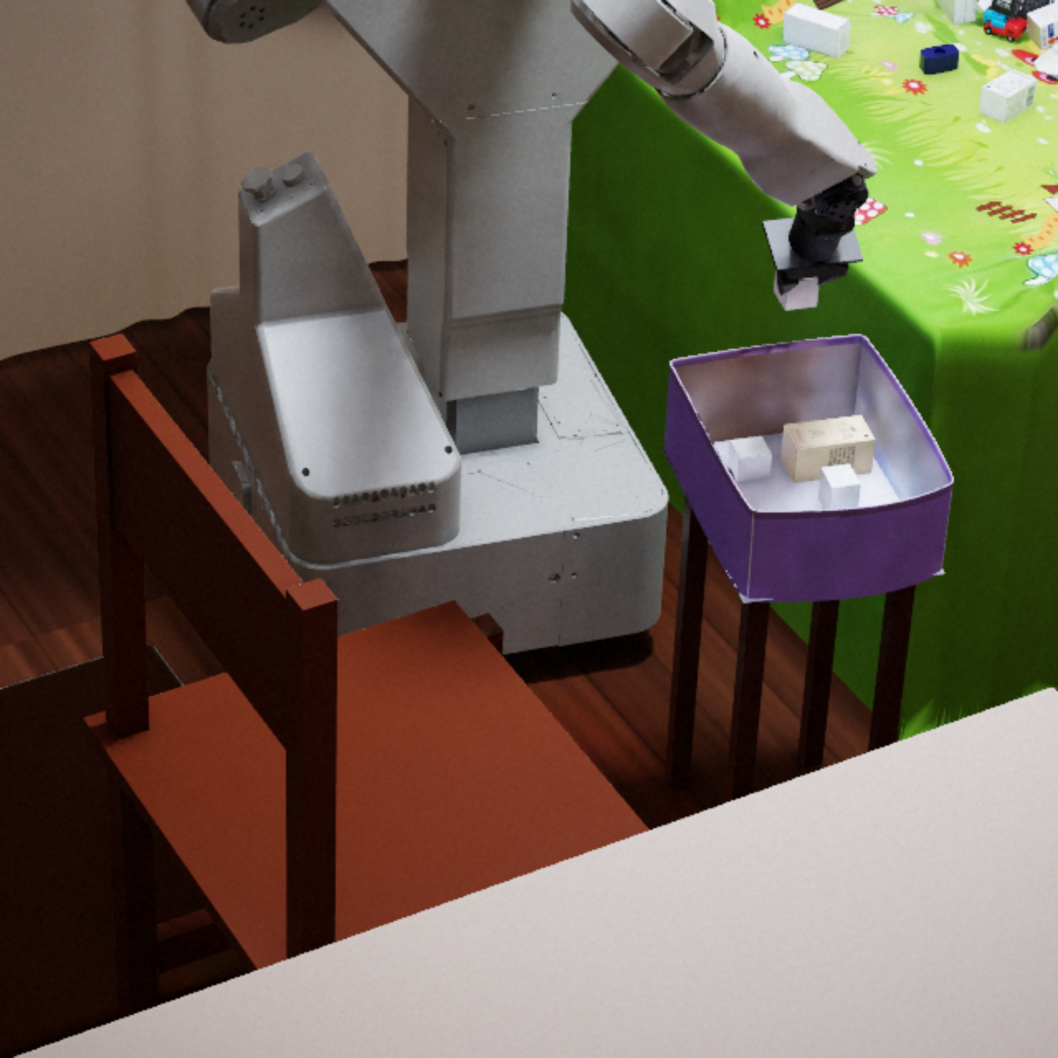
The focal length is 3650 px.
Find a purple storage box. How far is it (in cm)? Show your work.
Pixel: (726, 387)
Edge pixels: (683, 488), (941, 453)
Size in the image = sqrt((941 - 683)^2 + (488 - 453)^2) = 260 px
Real size ≈ 30.4 cm
Distance = focal length * real size / size in the image = 3650 * 30.4 / 260 = 426.8 cm
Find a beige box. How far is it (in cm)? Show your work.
Pixel: (837, 440)
Edge pixels: (782, 454), (874, 443)
Size in the image = sqrt((874 - 782)^2 + (454 - 443)^2) = 93 px
Real size ≈ 10.8 cm
Distance = focal length * real size / size in the image = 3650 * 10.8 / 93 = 423.9 cm
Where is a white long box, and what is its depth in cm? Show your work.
Pixel: (810, 35)
Edge pixels: (783, 20), (849, 42)
Size in the image = sqrt((849 - 783)^2 + (42 - 20)^2) = 70 px
Real size ≈ 9.2 cm
Distance = focal length * real size / size in the image = 3650 * 9.2 / 70 = 479.7 cm
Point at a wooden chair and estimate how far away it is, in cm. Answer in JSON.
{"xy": [453, 761], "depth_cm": 376.8}
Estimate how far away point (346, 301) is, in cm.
449.8
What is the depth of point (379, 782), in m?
3.74
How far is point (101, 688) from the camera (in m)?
4.61
